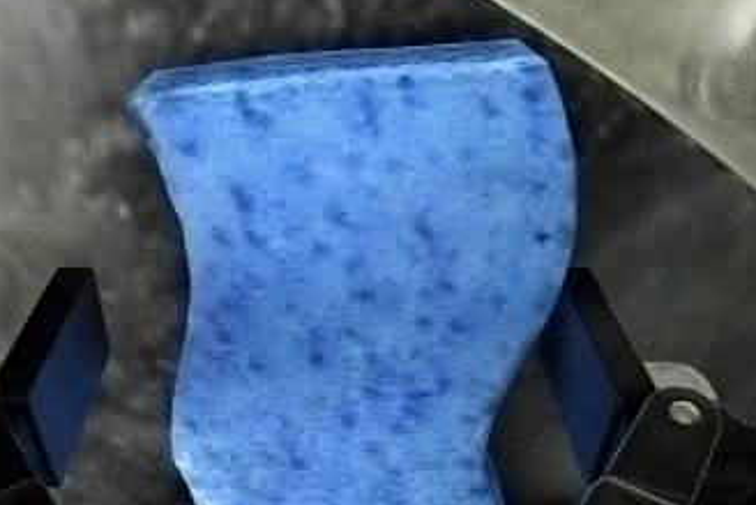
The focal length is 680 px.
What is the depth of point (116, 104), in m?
0.132
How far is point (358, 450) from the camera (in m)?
0.135
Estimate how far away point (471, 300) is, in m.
0.119
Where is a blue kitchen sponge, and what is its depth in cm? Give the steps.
Location: (346, 404)
Opposite edges: (189, 316), (566, 274)
Apparent size = √((566 − 189)² + (316 − 274)²) = 379 px
Real size ≈ 6.9 cm
Distance = focal length × real size ÷ apparent size = 680 × 6.9 ÷ 379 = 12.4 cm
